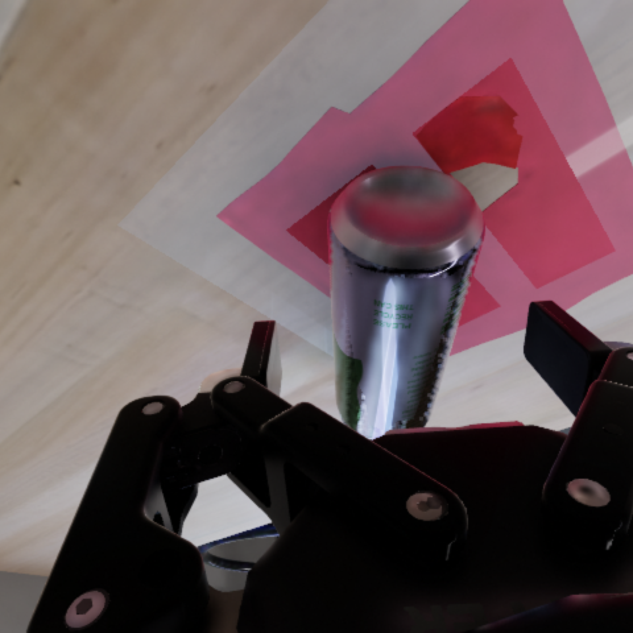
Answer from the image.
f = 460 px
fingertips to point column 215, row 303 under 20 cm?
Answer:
Yes.
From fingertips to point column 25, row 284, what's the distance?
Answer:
17 cm.
